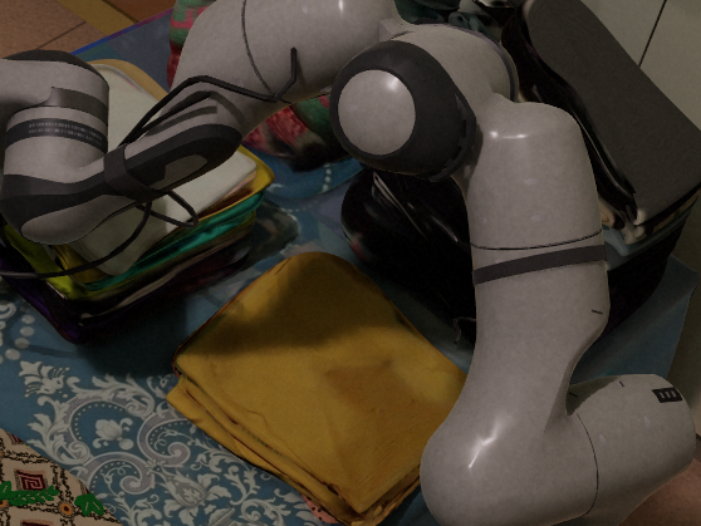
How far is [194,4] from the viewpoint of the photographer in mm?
1936

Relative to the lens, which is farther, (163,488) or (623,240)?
(623,240)

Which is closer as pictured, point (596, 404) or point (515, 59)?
point (596, 404)

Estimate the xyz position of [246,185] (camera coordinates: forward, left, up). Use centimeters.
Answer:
(174.4, 12.1, 9.1)

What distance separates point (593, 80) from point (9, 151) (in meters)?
0.714

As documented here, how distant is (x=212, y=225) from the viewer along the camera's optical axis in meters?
1.731

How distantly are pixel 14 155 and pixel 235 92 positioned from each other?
10.19 inches

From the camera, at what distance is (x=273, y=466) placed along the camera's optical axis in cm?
162.6

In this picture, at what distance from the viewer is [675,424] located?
1269mm

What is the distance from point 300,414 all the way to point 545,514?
1.601 ft

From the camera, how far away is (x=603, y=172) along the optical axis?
1706mm

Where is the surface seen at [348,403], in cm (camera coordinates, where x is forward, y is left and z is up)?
(167.6, 0.2, -15.8)

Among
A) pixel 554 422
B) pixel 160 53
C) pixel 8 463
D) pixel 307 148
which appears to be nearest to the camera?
pixel 554 422

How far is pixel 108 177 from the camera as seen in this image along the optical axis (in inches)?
52.51

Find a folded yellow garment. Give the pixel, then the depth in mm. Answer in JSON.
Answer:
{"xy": [359, 368], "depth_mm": 1721}

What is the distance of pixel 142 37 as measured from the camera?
212.0cm

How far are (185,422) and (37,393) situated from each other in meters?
0.169

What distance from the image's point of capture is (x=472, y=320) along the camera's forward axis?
139.0 cm
